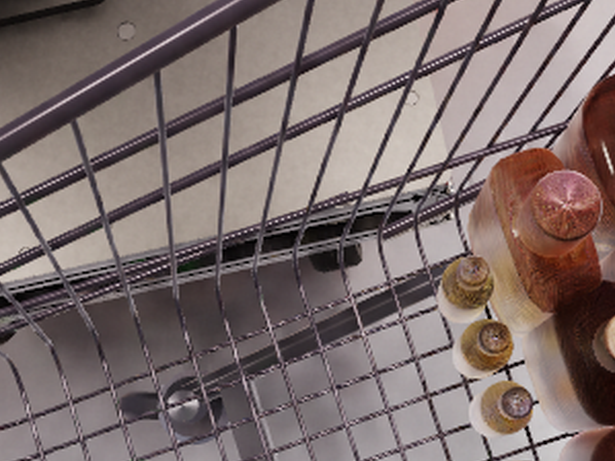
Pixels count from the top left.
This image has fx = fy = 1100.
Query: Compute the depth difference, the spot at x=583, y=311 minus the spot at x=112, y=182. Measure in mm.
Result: Approx. -201 mm
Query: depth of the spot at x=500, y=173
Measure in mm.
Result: Approx. 558 mm
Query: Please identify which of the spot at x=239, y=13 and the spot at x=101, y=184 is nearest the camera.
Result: The spot at x=239, y=13
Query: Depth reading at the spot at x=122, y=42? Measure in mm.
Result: Approx. 756 mm
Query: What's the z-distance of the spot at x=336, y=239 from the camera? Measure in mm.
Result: Approx. 820 mm
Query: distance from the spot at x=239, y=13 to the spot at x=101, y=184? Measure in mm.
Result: Approx. 376 mm
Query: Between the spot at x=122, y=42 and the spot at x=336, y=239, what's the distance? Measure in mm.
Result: Approx. 204 mm
